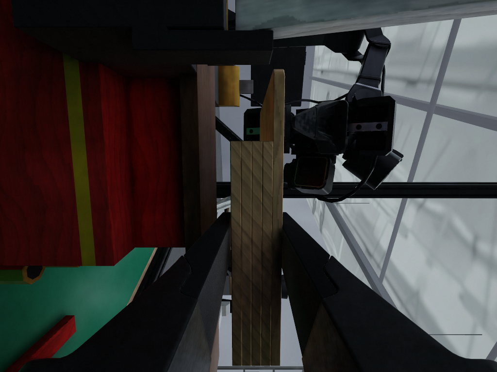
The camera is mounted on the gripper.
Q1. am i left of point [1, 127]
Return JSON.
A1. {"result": false}

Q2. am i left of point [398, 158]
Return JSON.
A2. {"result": true}

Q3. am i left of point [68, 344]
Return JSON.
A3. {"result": false}

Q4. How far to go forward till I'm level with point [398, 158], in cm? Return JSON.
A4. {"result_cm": 22}

